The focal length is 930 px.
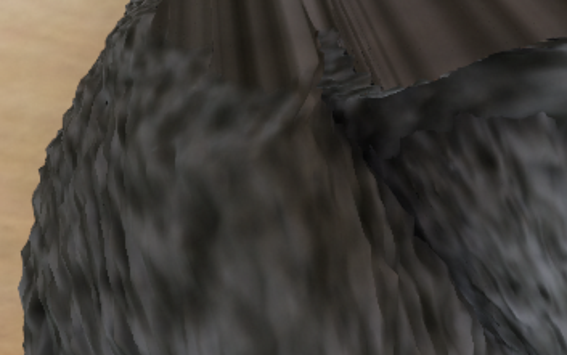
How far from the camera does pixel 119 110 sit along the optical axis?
0.084m

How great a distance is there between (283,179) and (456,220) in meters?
0.014

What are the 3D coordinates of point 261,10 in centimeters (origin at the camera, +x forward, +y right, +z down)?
(8.9, -0.2, -1.6)

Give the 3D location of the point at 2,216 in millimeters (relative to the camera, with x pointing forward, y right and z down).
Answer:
(159, -45, 6)

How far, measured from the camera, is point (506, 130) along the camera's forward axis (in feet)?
0.225

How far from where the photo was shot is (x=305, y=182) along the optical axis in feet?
0.212

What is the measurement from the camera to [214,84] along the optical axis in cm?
7.9

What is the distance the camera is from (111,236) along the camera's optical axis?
0.245 ft

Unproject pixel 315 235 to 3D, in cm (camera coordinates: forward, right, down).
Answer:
(6.3, 0.2, 0.4)

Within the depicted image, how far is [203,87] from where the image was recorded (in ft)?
0.260

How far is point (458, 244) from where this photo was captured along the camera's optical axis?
0.070 meters

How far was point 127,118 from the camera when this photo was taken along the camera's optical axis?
81 millimetres

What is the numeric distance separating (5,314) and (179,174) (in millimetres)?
99

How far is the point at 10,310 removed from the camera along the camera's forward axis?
16.0 cm

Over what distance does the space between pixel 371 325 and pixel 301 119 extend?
1.6 cm

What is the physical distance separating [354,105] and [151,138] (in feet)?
0.057
